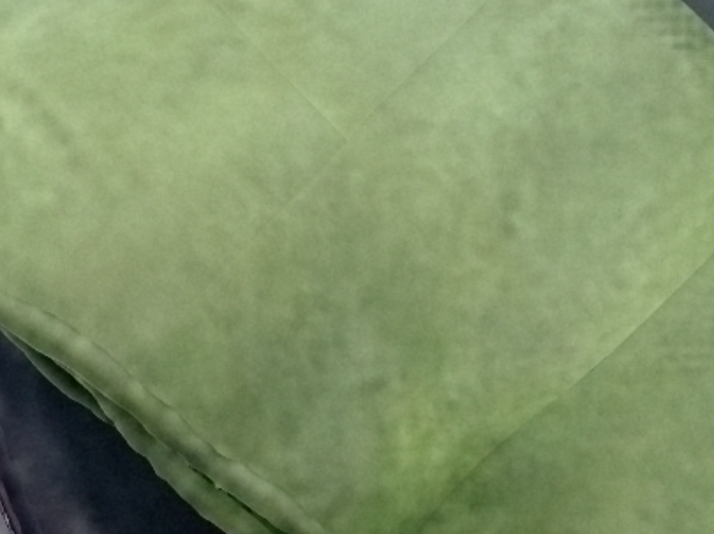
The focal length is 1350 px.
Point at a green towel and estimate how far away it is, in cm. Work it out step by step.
Location: (362, 81)
Edges: (187, 502), (696, 14)
Size in the image = sqrt((696 - 187)**2 + (502 - 14)**2) = 705 px
Real size ~ 7.0 cm
Depth = focal length * real size / size in the image = 1350 * 7.0 / 705 = 13.4 cm
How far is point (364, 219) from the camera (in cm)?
13.2
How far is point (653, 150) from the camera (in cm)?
13.5
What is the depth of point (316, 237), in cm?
13.1
